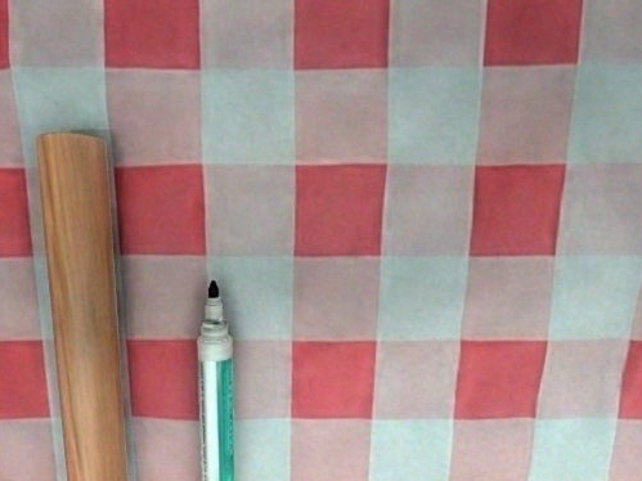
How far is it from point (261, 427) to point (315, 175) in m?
0.124

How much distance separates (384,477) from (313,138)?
0.172 meters

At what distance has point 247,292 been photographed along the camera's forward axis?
182 millimetres

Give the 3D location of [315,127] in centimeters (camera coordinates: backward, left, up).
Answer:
(-18.5, 0.7, 4.8)

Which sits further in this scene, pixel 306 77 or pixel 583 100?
pixel 583 100

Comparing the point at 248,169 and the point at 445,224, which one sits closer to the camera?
the point at 248,169

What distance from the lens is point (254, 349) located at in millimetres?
182

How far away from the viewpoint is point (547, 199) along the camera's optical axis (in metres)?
0.211

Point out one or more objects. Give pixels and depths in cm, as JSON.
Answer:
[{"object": "white marker", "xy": [223, 435], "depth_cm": 16.4}, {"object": "brown wooden rod", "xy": [80, 284], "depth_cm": 14.2}]

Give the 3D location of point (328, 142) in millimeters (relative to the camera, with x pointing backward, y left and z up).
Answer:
(-186, 1, 41)

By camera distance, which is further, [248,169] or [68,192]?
[248,169]

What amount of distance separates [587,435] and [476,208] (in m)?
0.130

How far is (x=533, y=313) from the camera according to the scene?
0.682 feet

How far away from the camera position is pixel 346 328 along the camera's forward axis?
19.0cm

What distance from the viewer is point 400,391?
196 mm

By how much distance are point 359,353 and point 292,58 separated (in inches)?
5.40

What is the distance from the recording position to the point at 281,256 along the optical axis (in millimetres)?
183

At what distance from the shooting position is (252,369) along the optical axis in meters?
0.182
